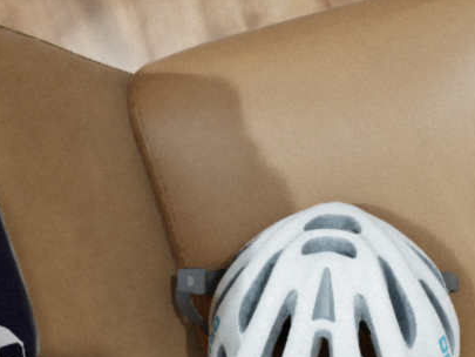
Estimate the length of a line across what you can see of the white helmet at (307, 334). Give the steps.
Actual size ≈ 20.3 cm
Endpoints: (205, 334), (459, 334)
Size in the image = 459 − 205 = 254 px
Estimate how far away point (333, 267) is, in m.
0.395
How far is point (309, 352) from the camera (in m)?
0.397
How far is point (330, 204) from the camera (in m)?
0.457
